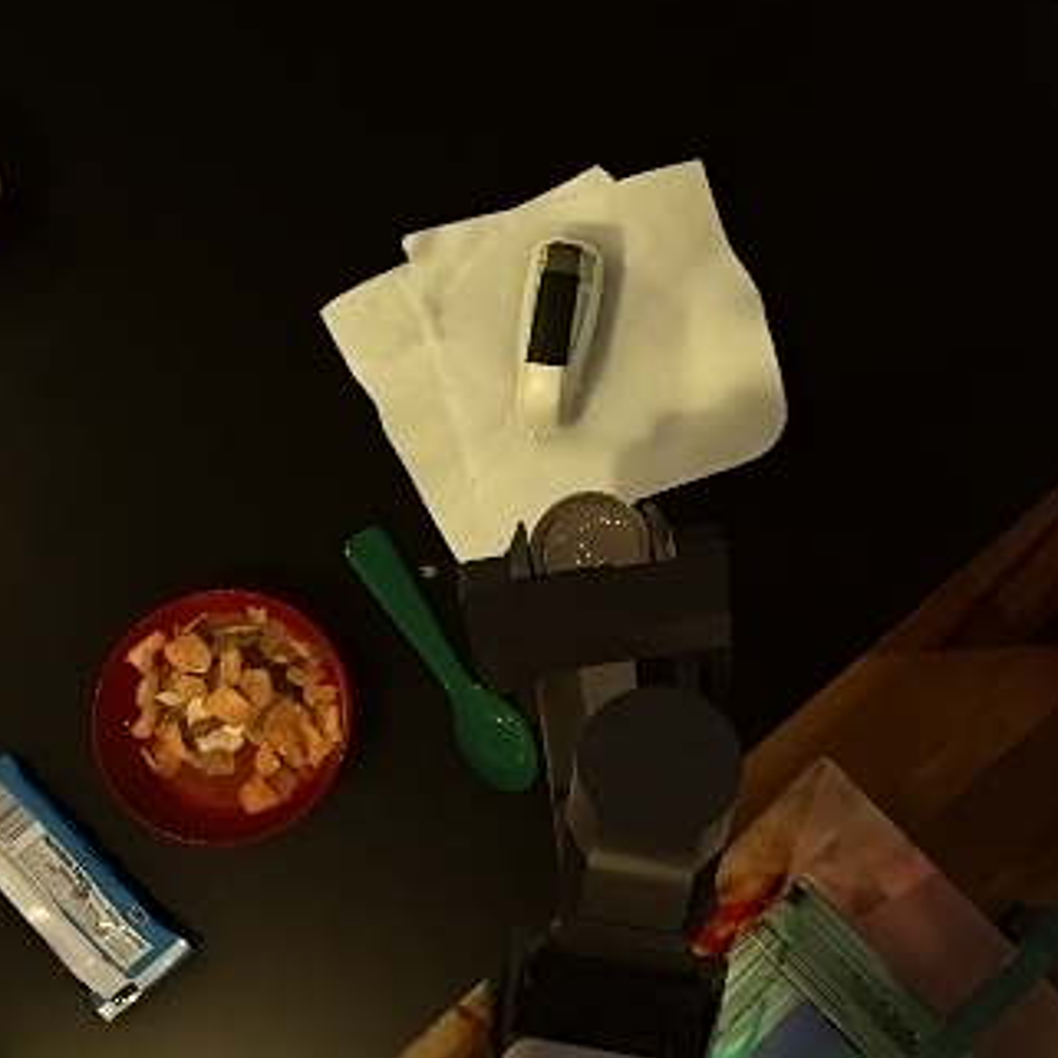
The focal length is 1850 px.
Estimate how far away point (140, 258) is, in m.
0.964
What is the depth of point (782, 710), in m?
0.947
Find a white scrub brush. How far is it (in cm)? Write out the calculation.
Pixel: (561, 275)
Edge pixels: (542, 434), (571, 234)
Size in the image = √((571 − 542)² + (434 − 234)²) = 202 px
Actual size ≈ 10.8 cm
Depth = focal length × actual size ÷ size in the image = 1850 × 10.8 ÷ 202 = 98.9 cm
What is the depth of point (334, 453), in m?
0.953
